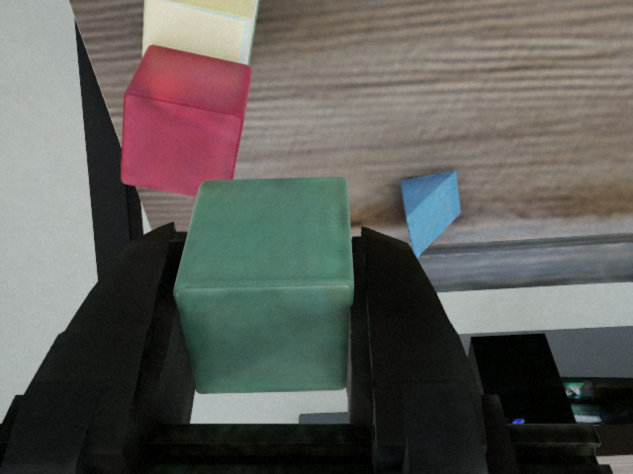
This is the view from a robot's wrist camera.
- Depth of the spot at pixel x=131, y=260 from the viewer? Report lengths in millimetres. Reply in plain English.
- In camera coordinates, the spot at pixel x=131, y=260 has a depth of 104 mm.
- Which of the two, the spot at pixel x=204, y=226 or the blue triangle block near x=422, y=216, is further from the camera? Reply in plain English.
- Of the spot at pixel x=204, y=226 and the blue triangle block near x=422, y=216, the one farther from the camera is the blue triangle block near x=422, y=216.
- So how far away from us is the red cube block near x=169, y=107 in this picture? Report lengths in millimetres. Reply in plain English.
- The camera is separated from the red cube block near x=169, y=107 by 147 mm.
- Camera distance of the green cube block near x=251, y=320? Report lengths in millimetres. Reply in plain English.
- In camera coordinates, the green cube block near x=251, y=320 has a depth of 100 mm.
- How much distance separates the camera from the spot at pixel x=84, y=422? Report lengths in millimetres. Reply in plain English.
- In camera coordinates, the spot at pixel x=84, y=422 has a depth of 79 mm.
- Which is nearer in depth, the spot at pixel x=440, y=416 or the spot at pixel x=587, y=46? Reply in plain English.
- The nearer to the camera, of the spot at pixel x=440, y=416 and the spot at pixel x=587, y=46, is the spot at pixel x=440, y=416.
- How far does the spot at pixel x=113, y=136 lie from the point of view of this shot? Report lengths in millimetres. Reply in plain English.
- The spot at pixel x=113, y=136 is at a depth of 298 mm.
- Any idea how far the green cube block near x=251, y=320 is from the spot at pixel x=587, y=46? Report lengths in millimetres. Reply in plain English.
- From the green cube block near x=251, y=320 to the spot at pixel x=587, y=46 it is 228 mm.
